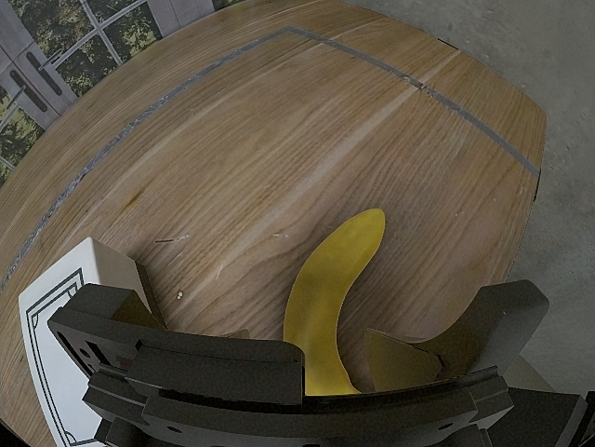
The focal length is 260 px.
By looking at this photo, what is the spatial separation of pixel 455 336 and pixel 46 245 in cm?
42.0

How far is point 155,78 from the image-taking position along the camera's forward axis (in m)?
0.349

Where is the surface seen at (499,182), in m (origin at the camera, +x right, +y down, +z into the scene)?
(0.243, -0.050, 0.243)

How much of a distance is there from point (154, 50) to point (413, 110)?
511 mm

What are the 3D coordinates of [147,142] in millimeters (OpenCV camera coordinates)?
(-194, -104, 285)

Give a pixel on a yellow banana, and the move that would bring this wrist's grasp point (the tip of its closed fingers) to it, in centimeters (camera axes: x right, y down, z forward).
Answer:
[341,250], offset (2.6, -5.1, 3.3)

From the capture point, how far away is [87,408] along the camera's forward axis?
0.317 feet

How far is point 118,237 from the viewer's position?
0.233 meters

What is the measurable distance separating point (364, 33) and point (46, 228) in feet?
2.014

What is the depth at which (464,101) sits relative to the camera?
29.9cm

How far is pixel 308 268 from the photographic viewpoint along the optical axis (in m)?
0.185

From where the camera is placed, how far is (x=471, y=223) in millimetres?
224

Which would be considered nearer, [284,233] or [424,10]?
[284,233]

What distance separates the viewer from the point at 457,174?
0.248m

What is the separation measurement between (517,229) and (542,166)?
1.229ft

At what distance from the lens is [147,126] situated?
11.74 inches

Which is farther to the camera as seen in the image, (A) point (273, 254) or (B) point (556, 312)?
(B) point (556, 312)

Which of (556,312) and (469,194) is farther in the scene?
(556,312)
